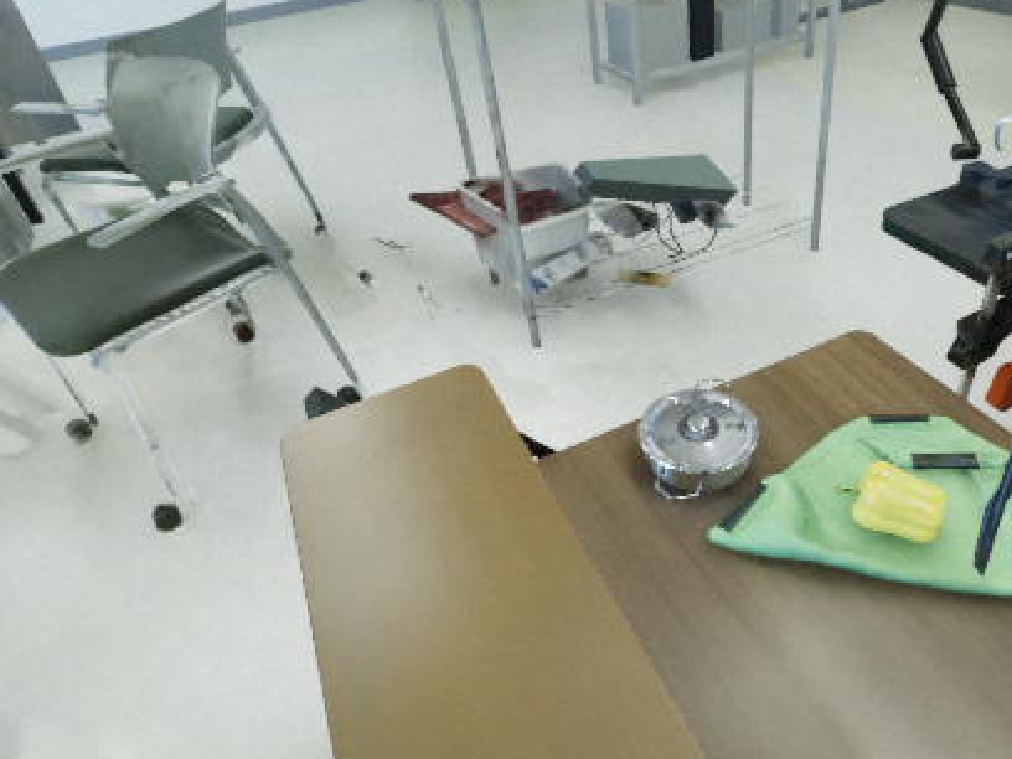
Let me know whether the silver pot lid at x=710, y=445 exceeds 8cm in width.
Yes.
Guess how far the yellow bell pepper at x=886, y=507 is from the lens. Tell me briefly.
Maybe 51.9cm.
